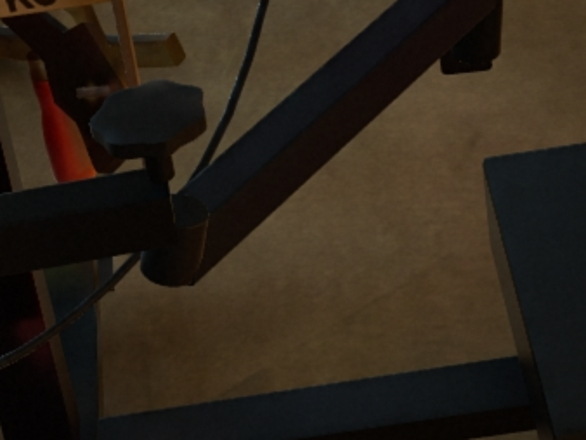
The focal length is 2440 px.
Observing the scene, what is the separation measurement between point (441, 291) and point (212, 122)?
37.7cm

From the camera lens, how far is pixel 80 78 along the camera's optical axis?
137.1 centimetres

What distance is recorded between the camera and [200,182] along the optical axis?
32.08 inches

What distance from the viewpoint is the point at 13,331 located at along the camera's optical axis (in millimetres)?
1790

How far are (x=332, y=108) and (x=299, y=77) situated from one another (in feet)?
5.43

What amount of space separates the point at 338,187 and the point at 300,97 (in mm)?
1482

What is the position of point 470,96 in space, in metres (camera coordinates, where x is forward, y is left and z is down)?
(2.434, -0.176, -0.123)

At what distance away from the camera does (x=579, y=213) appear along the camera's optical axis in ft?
6.30

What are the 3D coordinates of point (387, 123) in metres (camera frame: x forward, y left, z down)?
(2.414, -0.093, -0.095)

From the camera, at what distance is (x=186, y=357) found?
7.086 feet

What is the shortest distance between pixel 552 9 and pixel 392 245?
1.361 ft

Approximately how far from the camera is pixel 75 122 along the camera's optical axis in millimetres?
1385

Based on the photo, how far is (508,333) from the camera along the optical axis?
213.1 cm

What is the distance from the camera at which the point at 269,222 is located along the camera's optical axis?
2.31 meters

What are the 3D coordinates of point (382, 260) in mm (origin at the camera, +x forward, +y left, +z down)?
(2237, -82, 37)

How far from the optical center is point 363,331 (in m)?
2.16
